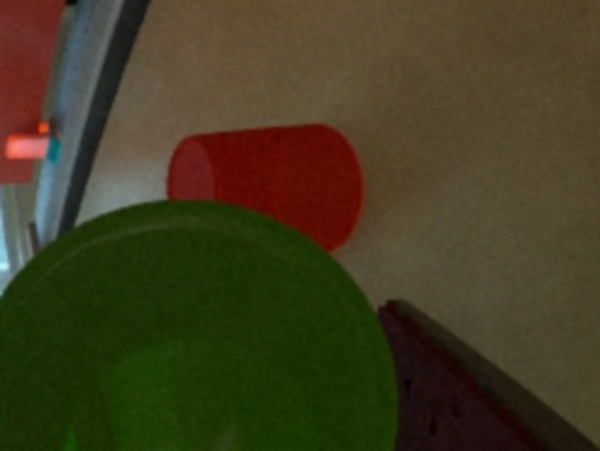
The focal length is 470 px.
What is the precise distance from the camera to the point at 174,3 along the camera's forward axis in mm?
394

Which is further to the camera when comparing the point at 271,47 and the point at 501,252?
the point at 271,47

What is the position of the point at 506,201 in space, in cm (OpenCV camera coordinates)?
(8.7, -1.3, 18.7)

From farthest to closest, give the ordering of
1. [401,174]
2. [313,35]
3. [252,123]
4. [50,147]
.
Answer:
[50,147] > [252,123] > [313,35] > [401,174]

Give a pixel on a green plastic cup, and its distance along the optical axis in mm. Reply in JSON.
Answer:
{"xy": [167, 396], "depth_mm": 49}

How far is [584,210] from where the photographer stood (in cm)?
16.1

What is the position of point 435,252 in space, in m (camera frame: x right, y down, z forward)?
(0.064, 0.011, 0.216)

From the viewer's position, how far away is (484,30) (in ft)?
0.61

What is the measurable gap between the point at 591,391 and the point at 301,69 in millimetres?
227

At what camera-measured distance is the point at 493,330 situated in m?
0.19

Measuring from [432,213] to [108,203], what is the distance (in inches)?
18.23

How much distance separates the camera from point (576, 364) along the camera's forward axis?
162 millimetres

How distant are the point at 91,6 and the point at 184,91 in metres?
0.19

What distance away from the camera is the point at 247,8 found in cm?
31.2

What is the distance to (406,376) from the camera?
6.5 centimetres

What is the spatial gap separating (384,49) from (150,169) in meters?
0.30

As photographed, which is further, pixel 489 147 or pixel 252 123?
pixel 252 123

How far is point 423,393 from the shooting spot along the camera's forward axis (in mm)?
59
